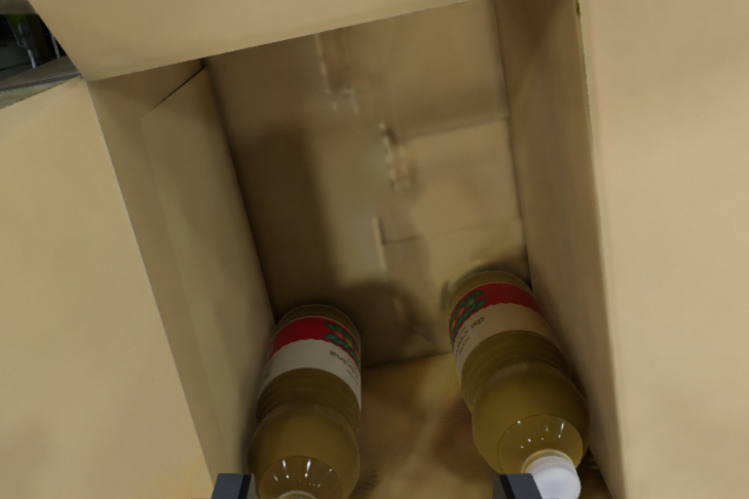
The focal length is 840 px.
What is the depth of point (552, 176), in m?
0.53
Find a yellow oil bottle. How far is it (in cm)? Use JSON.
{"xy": [504, 399], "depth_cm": 53.1}
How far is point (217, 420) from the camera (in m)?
0.52
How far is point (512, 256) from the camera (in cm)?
71.9
